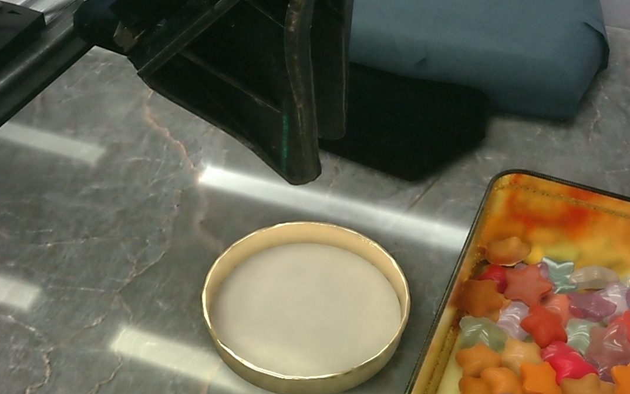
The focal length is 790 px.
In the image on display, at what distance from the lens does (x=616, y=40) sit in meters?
0.511

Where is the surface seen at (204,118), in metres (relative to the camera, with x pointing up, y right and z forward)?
(0.031, -0.043, 0.309)

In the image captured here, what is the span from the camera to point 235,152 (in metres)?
0.419

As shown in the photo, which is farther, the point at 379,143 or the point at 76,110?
the point at 76,110

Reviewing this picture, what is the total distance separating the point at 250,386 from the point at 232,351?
1.7 cm

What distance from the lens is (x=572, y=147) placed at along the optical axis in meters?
0.427

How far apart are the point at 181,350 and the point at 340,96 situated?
0.408 feet

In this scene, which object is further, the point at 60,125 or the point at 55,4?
the point at 55,4

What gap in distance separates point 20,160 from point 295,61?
0.201m

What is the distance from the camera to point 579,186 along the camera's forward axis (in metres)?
0.318

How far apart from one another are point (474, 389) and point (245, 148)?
18.5cm

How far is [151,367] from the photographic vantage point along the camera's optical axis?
1.041 ft

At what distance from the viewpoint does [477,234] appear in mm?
334

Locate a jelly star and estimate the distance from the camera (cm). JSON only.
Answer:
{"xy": [589, 312], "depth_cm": 32.2}

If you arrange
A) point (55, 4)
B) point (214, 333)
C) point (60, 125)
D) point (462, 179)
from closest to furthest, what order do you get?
1. point (214, 333)
2. point (462, 179)
3. point (60, 125)
4. point (55, 4)

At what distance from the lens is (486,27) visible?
45.4 cm

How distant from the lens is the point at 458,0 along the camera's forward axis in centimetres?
47.6

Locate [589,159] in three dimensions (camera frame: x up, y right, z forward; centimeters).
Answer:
(2.0, 14.6, 42.0)
